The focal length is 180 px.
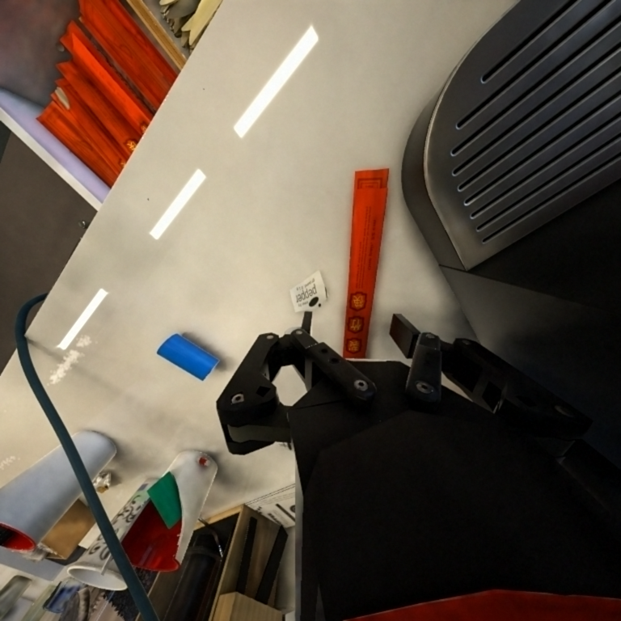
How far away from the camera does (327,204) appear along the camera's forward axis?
16.6 centimetres

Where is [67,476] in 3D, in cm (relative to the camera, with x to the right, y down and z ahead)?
(-36.2, 24.7, 27.0)

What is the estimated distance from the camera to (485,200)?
12.3 centimetres

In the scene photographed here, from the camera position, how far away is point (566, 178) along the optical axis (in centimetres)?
11.5

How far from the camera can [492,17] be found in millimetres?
119

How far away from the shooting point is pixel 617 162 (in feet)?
0.364

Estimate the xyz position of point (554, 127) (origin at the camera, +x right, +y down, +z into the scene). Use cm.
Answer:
(14.4, -10.8, 10.7)

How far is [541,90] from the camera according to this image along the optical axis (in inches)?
4.00

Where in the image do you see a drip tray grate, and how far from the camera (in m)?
(440, 132), 0.111 m

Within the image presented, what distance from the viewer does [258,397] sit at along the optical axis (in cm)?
7.3

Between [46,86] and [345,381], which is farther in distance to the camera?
[46,86]

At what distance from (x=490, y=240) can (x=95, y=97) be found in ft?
1.519

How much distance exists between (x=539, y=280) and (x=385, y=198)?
0.116 meters

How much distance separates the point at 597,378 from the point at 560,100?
15.5 centimetres

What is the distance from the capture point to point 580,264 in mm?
91

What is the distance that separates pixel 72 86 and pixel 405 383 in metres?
0.473

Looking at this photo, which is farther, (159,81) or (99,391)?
(99,391)

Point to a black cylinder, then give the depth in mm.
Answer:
[199, 573], 382 mm

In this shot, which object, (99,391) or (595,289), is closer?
(595,289)
